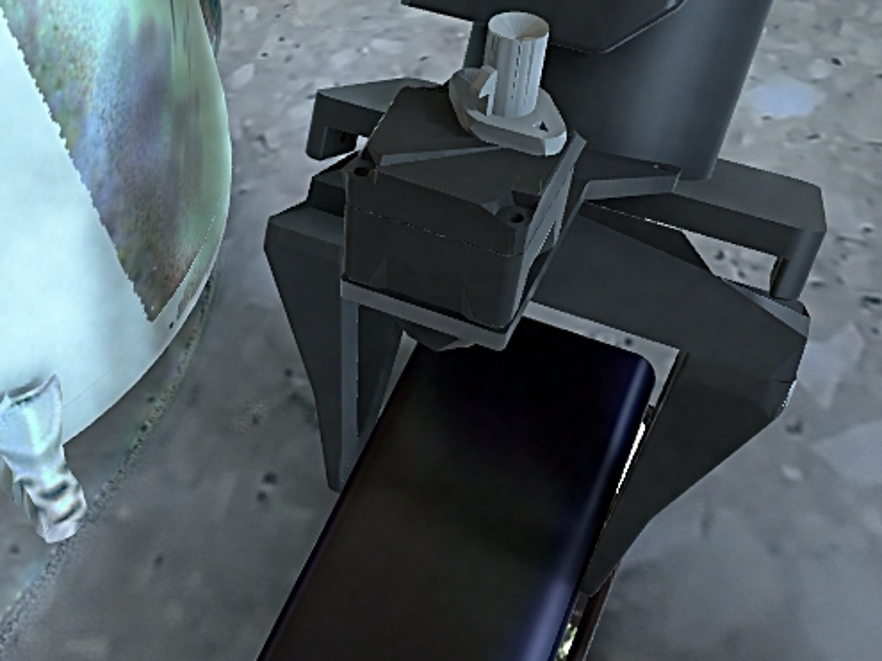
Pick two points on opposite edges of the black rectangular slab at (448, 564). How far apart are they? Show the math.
Physical size ≈ 6.4 cm
Edge pixels: (333, 506), (568, 624)
Size in pixels = √((568 − 333)² + (624 − 506)²) = 263 px
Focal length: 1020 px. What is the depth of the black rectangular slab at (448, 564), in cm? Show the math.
Depth = focal length × physical size / size in pixels = 1020 × 6.4 / 263 = 24.8 cm
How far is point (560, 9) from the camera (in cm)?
18.1
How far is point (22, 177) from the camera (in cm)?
23.9
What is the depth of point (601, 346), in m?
0.281
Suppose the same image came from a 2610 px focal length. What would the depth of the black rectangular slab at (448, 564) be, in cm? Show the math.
Depth = focal length × physical size / size in pixels = 2610 × 6.4 / 263 = 63.5 cm
